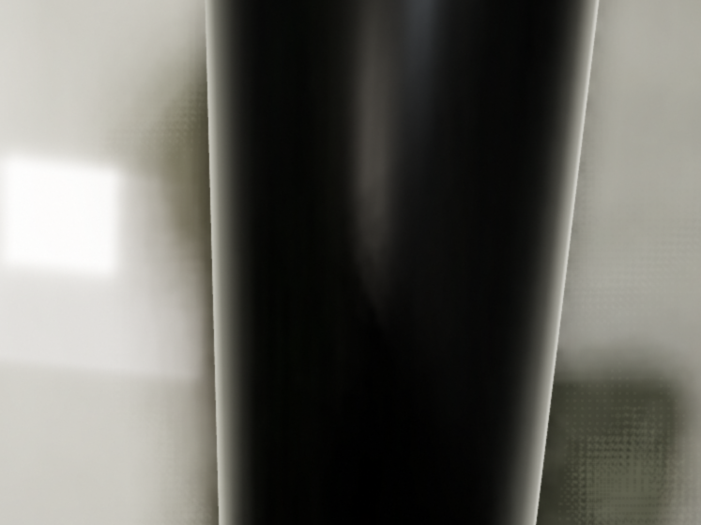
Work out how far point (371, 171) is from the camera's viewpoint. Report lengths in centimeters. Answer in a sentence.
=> Seen from the camera, point (371, 171) lies at a depth of 6.2 cm.
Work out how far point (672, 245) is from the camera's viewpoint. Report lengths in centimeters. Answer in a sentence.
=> Seen from the camera, point (672, 245) lies at a depth of 10.1 cm.
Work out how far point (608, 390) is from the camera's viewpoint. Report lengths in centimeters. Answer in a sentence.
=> Seen from the camera, point (608, 390) lies at a depth of 10.7 cm.
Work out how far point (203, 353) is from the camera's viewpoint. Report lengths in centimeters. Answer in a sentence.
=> Seen from the camera, point (203, 353) lies at a depth of 10.5 cm.
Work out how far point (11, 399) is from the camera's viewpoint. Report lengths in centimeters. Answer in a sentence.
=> Seen from the camera, point (11, 399) lies at a depth of 10.6 cm.
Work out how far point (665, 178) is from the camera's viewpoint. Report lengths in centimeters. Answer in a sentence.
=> Seen from the camera, point (665, 178) lies at a depth of 9.8 cm.
